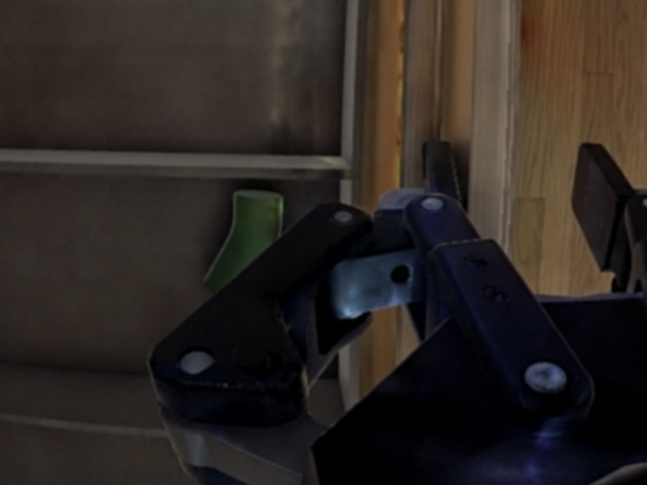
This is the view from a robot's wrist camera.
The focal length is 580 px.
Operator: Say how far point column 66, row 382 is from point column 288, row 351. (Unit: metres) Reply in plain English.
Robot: I'd say 0.235 m.
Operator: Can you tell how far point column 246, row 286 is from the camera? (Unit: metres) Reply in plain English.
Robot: Approximately 0.098 m.
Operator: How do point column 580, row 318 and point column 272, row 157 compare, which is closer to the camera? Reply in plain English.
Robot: Point column 580, row 318, I think.
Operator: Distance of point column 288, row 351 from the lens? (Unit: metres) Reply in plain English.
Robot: The camera is 0.084 m from point column 288, row 351.
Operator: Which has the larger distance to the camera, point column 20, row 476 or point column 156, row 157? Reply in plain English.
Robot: Farther: point column 20, row 476
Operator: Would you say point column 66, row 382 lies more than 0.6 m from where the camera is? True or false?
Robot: False.
